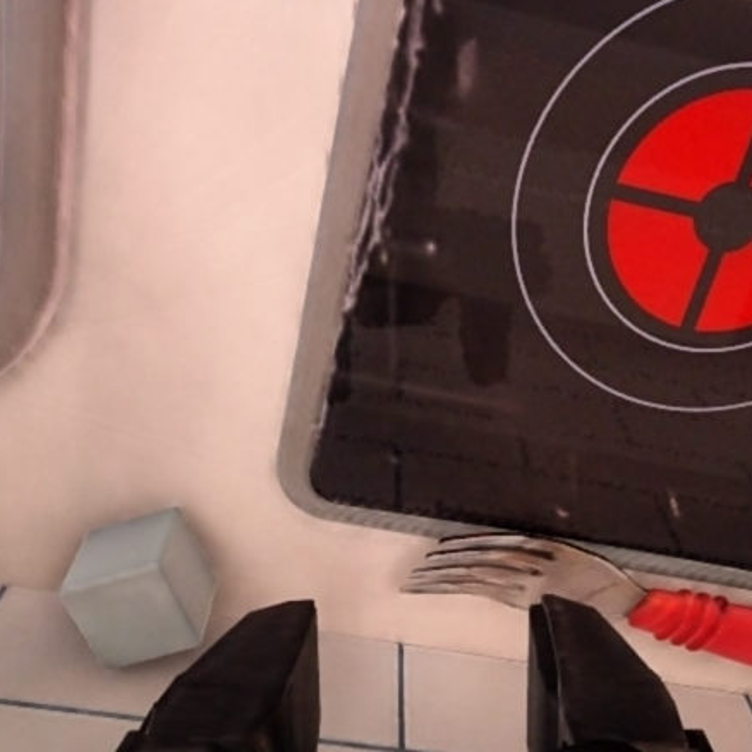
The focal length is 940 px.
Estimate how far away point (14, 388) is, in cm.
20.9
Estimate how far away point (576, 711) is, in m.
0.123
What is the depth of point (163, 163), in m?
0.188
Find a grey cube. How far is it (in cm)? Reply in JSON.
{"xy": [121, 569], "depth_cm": 20.5}
